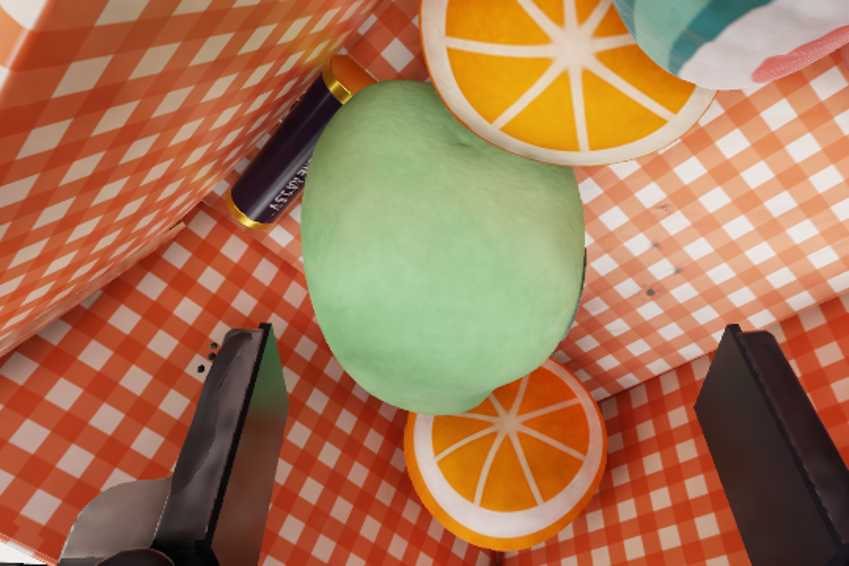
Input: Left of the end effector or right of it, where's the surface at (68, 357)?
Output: Left.
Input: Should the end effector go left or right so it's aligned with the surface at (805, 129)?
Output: Right.
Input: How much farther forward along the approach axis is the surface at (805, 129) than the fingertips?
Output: About 1.8 inches.
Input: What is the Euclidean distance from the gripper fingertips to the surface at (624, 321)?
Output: About 3.2 inches.
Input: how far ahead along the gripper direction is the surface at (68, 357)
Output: About 0.7 inches.
